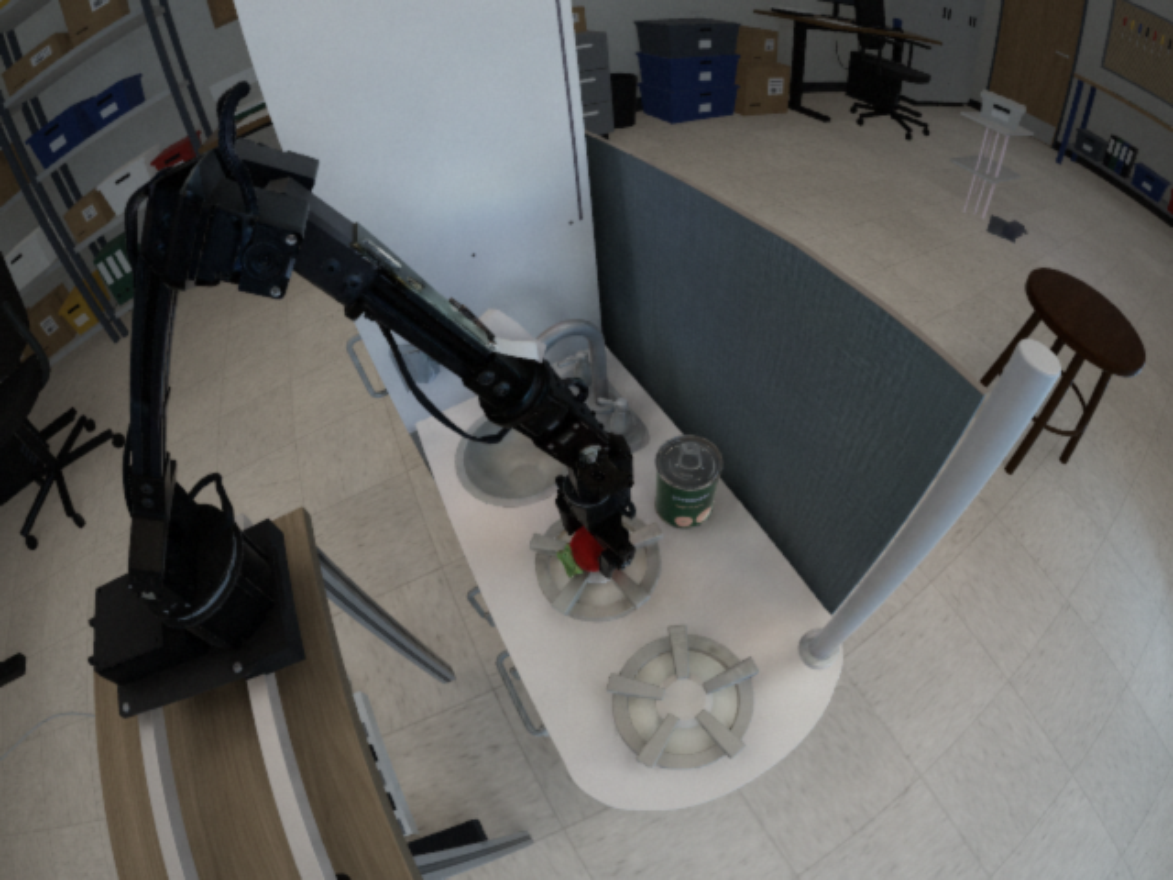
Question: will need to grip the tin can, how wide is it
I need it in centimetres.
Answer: 6.2 cm

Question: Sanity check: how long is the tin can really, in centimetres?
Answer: 10.3 cm

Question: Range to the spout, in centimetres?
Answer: 61.6 cm

